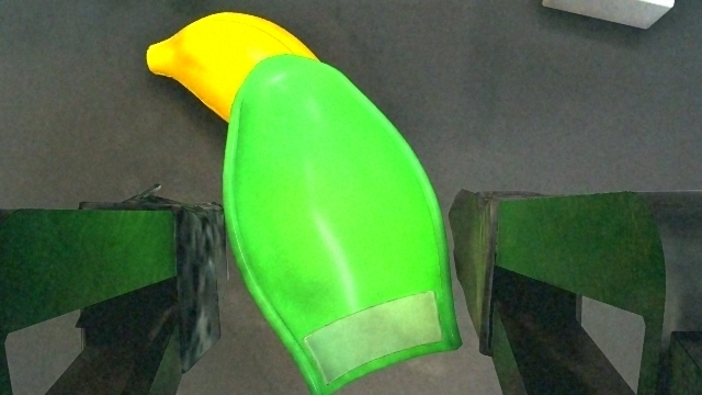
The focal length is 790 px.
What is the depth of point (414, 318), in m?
0.129
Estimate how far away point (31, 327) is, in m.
0.246
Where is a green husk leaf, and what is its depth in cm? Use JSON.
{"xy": [351, 183], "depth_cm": 13.7}
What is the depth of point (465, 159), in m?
0.256
